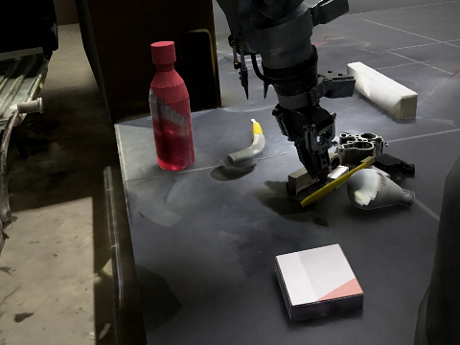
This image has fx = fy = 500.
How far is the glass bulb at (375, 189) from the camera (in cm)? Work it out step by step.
Real span ≈ 8.2 cm
Edge pixels: (346, 189), (405, 189)
Apparent span = 405 - 346 = 59 px
Distance = focal length × real span / apparent span = 500 × 8.2 / 59 = 69.5 cm
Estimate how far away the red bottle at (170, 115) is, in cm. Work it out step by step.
Real span ≈ 18.3 cm
Edge pixels: (164, 64), (178, 170)
Apparent span = √((178 - 164)² + (170 - 64)²) = 107 px
Distance = focal length × real span / apparent span = 500 × 18.3 / 107 = 85.5 cm
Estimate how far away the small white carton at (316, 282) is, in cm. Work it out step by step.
Real span ≈ 8.1 cm
Edge pixels: (280, 289), (354, 275)
Apparent span = √((354 - 280)² + (289 - 275)²) = 75 px
Distance = focal length × real span / apparent span = 500 × 8.1 / 75 = 54.0 cm
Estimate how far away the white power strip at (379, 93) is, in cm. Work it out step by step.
Real span ≈ 6.0 cm
Edge pixels: (374, 103), (388, 77)
Apparent span = √((388 - 374)² + (103 - 77)²) = 30 px
Distance = focal length × real span / apparent span = 500 × 6.0 / 30 = 100.0 cm
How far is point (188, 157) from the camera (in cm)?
86.6
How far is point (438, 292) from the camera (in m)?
0.329
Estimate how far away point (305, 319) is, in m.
0.519
